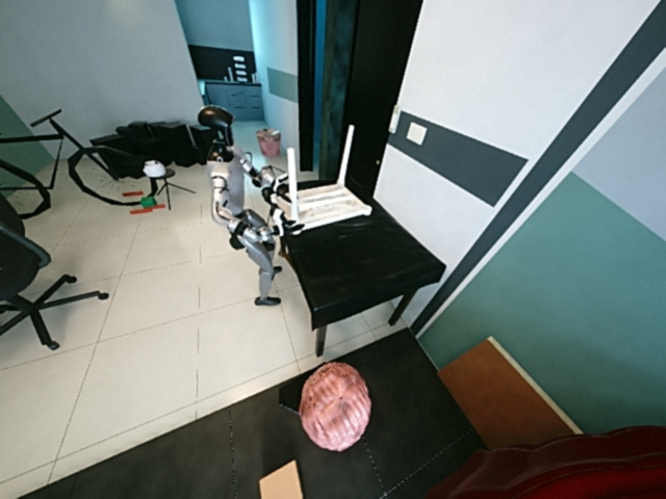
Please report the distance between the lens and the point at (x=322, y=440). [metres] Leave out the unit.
0.933

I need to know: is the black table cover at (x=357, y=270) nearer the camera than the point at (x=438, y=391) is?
Yes

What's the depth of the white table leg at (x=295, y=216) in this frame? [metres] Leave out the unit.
1.100

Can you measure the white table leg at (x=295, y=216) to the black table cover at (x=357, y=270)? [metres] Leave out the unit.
0.439

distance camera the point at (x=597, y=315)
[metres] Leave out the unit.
0.668

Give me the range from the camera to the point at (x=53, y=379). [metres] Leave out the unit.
1.193

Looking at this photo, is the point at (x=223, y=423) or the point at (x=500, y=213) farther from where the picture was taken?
point at (x=223, y=423)

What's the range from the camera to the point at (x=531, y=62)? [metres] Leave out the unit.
0.682

